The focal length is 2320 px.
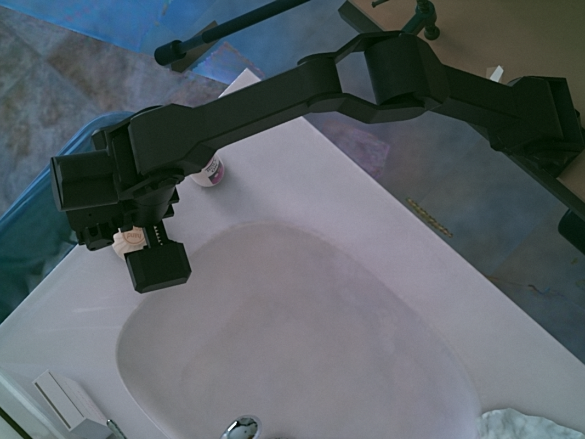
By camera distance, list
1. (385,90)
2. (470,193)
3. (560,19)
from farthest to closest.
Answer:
(470,193) > (560,19) > (385,90)

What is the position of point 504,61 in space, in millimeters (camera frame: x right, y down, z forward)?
(243, -181, 2655)

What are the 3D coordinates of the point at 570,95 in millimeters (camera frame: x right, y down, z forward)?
(304, -135, 2539)

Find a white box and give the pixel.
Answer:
[71,412]

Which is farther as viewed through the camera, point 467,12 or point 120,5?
point 120,5

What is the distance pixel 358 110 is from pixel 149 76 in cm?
134.0

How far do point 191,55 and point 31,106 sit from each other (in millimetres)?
260

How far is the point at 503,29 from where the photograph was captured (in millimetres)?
2666

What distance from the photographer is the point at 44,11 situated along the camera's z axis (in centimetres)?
363.3

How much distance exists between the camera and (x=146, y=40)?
359.3cm

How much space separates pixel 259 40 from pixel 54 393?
3.946ft

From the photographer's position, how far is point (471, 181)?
3.45 m

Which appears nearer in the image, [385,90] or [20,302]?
[385,90]

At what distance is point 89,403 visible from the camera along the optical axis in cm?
254.0

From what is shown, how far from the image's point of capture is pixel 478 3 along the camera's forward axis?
8.793ft

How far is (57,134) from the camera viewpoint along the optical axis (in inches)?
140.76

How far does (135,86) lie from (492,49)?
1028 mm

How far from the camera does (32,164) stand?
11.709ft
